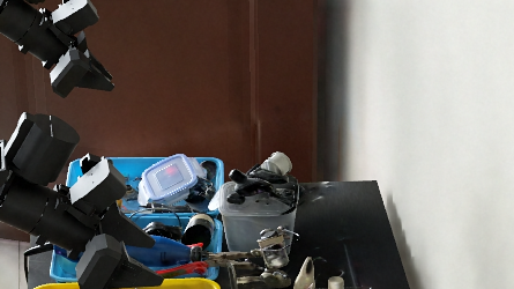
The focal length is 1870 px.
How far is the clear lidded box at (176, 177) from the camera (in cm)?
306.2
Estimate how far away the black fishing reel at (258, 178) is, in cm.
303.1
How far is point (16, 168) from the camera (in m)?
2.068
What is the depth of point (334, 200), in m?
3.065
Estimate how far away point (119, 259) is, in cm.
207.1
